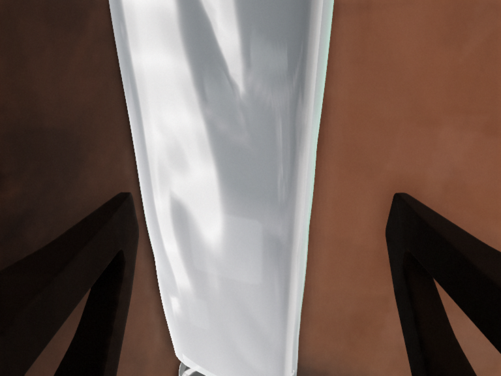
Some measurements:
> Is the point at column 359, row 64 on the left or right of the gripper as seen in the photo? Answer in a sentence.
The side of the gripper that the point at column 359, row 64 is on is the right.
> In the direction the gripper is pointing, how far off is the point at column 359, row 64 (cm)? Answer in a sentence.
The approach-axis offset between the TCP and the point at column 359, row 64 is 3 centimeters.
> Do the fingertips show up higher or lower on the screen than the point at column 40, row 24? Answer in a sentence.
In the photo, the fingertips appear lower than the point at column 40, row 24.
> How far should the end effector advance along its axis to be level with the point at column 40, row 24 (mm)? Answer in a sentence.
The fingertips would draw even with the point at column 40, row 24 after a forward move of 7 millimeters.
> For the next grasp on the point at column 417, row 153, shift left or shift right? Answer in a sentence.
The side of the gripper that the point at column 417, row 153 is on is the right.
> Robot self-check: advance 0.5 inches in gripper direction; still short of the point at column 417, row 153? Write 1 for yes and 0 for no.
1
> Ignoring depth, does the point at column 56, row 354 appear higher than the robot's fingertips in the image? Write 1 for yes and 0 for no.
0.
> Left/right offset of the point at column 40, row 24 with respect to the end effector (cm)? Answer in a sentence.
Lining my fingers up with the point at column 40, row 24 takes a sideways move of 5 centimeters to the left.
